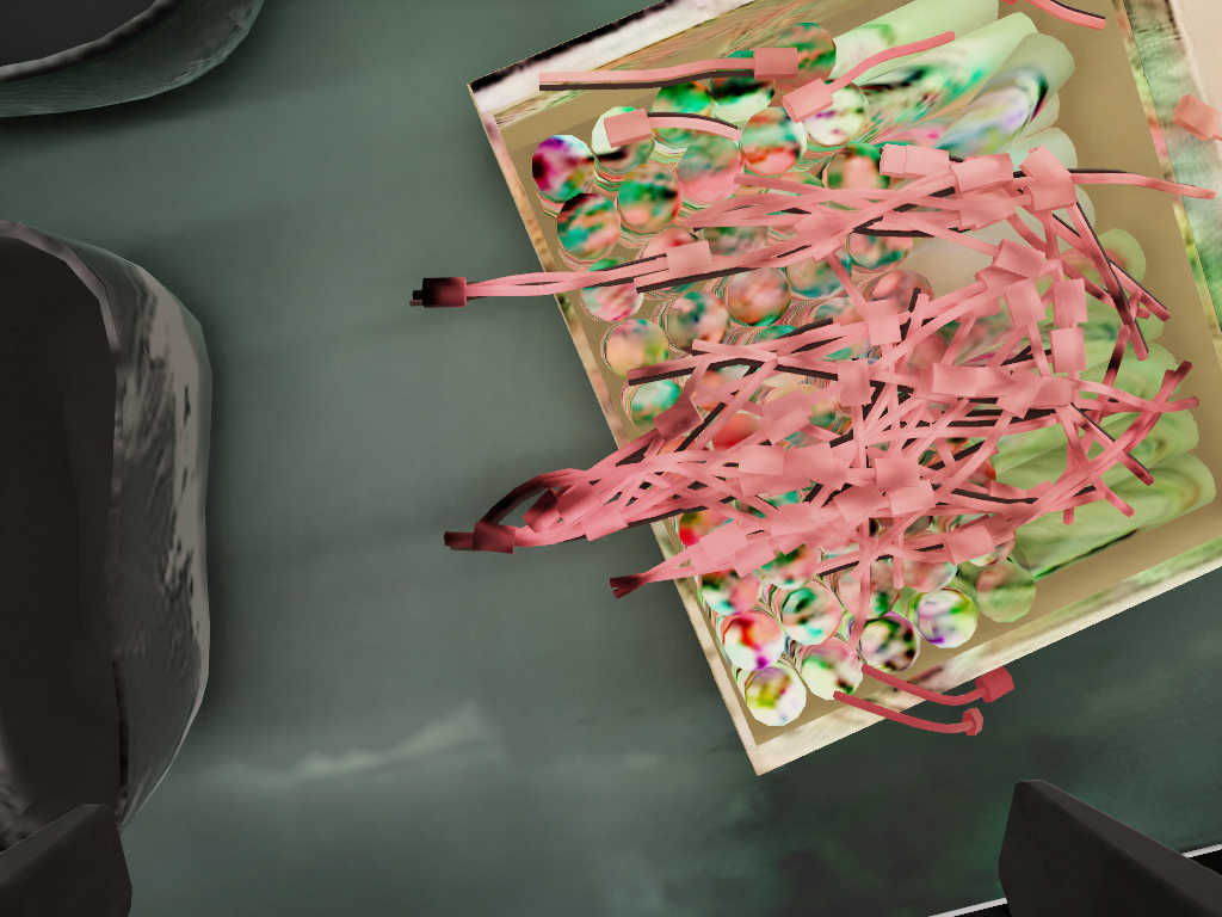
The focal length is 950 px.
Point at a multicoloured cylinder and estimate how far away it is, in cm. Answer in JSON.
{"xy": [1001, 118], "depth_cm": 21.1}
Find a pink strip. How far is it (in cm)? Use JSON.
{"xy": [722, 553], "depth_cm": 19.4}
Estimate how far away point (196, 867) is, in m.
0.271
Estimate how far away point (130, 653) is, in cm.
20.0
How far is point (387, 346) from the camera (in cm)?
25.4
